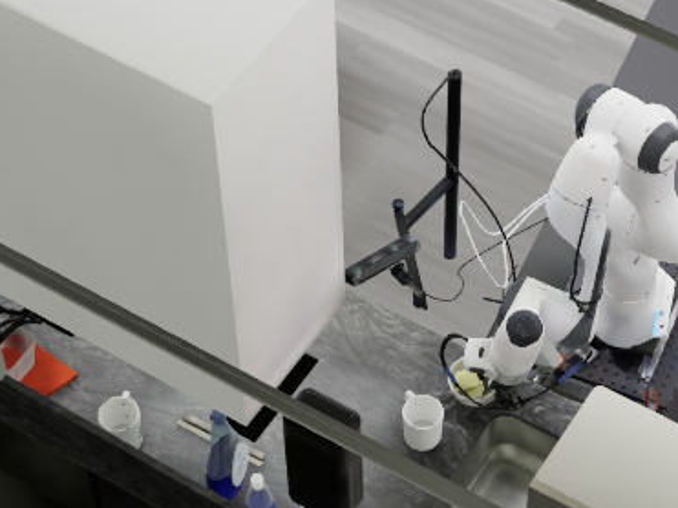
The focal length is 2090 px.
Seen from the camera, the white mug at x=423, y=423 lies at a depth of 4.19 m.
The camera depth at the spot at pixel x=558, y=426 is 4.19 m.
The camera is separated from the spot at pixel x=444, y=466 by 4.14 m.
